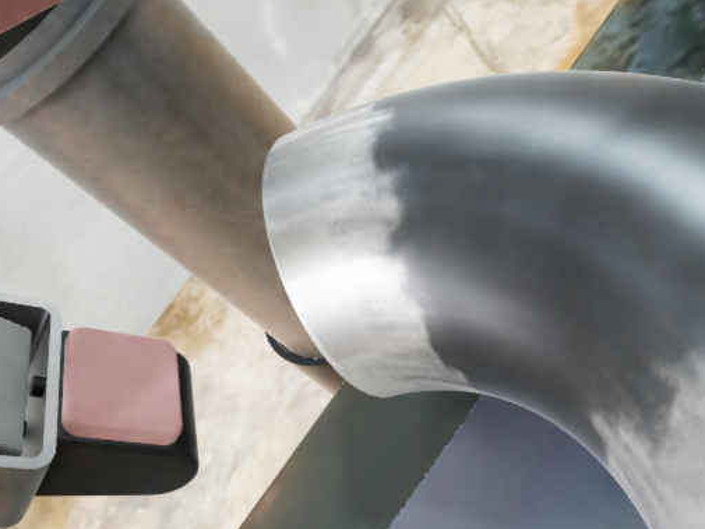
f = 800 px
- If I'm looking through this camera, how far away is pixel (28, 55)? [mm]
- 455 millimetres
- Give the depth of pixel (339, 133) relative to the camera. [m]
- 0.273 metres
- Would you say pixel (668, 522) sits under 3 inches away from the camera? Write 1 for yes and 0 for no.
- 0
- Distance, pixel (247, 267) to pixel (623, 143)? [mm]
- 434 millimetres
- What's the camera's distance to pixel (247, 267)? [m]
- 0.610 metres
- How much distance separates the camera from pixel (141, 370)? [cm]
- 14.3 centimetres
